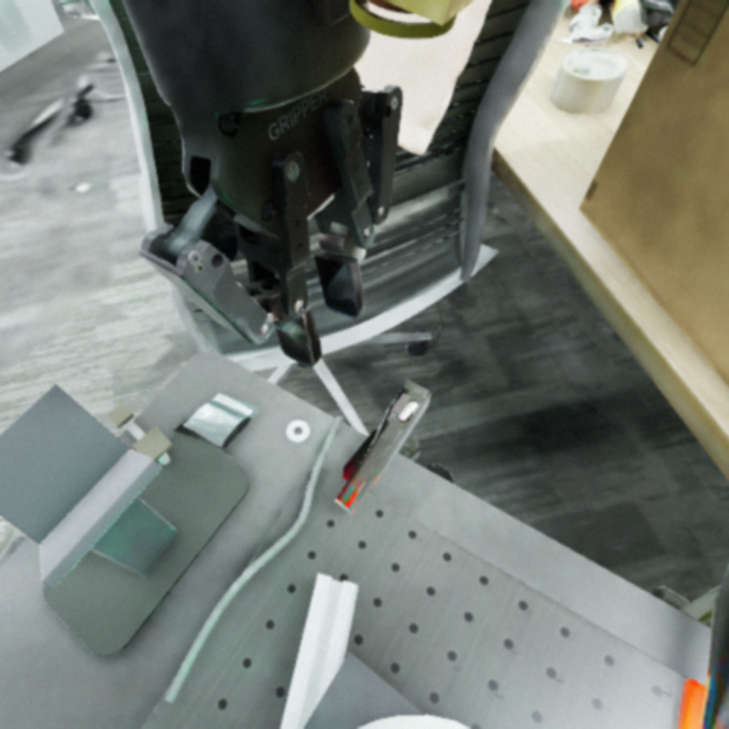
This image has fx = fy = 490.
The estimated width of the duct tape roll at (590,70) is 9 cm.
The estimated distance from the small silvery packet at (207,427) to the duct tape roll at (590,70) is 75 cm.
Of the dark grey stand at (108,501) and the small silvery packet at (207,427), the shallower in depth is the dark grey stand.
